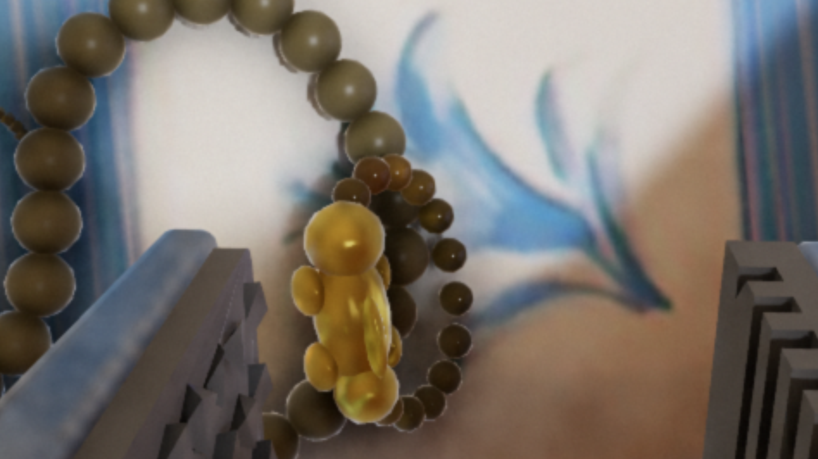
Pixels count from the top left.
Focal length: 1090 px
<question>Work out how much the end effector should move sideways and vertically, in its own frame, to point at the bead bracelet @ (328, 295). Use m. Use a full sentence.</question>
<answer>The sideways and vertical offset from the gripper's axis to the bead bracelet @ (328, 295) is 0.022m left and 0.022m down.</answer>
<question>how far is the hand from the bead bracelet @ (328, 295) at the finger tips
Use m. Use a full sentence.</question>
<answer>The distance from the fingertips to the bead bracelet @ (328, 295) is 0.073m.</answer>
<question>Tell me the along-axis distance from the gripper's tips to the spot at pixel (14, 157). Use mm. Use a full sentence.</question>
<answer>For the fingertips to be even with the spot at pixel (14, 157), the arm must advance 74mm.</answer>
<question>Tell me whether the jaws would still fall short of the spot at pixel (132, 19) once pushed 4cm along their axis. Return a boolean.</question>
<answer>true</answer>
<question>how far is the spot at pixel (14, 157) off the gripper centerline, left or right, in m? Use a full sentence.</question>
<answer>Centering the tool tip on the spot at pixel (14, 157) calls for a sideways translation of 0.063m left.</answer>
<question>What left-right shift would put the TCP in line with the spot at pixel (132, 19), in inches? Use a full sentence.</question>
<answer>Measured sideways from the fingers, the position of the spot at pixel (132, 19) is 1.9in left.</answer>
